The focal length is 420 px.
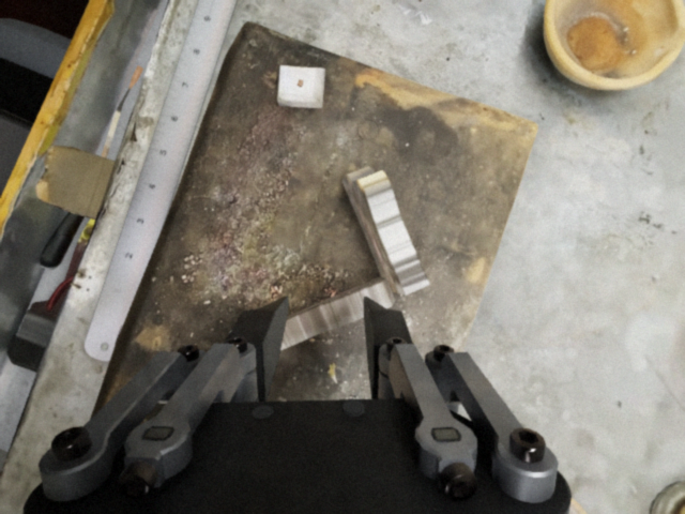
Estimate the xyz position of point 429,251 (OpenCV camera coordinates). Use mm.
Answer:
(58, -4, 277)

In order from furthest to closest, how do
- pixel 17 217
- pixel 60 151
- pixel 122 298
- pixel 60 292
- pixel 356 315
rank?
pixel 60 292 > pixel 17 217 > pixel 60 151 > pixel 122 298 > pixel 356 315

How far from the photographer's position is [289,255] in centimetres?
27.4

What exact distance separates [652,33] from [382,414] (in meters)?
0.354

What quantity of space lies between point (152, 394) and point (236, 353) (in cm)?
2.3

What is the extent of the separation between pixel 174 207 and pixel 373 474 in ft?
0.774

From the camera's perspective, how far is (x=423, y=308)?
27.6 centimetres

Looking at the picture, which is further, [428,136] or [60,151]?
[60,151]

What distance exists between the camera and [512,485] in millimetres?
69

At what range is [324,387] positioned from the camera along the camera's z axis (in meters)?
0.271

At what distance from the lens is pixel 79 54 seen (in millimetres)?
443

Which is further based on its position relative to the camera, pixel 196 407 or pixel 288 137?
pixel 288 137

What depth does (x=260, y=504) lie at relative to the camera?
69 mm

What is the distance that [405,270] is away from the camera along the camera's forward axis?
0.744 ft

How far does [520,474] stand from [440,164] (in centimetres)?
23.6

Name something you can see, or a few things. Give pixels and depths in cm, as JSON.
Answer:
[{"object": "small white box", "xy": [295, 94], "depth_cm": 26.9}, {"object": "black tool handle", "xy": [59, 245], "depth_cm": 48.8}]

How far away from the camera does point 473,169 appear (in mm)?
281

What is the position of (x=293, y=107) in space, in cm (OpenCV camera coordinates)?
(-3.2, -9.8, 27.7)
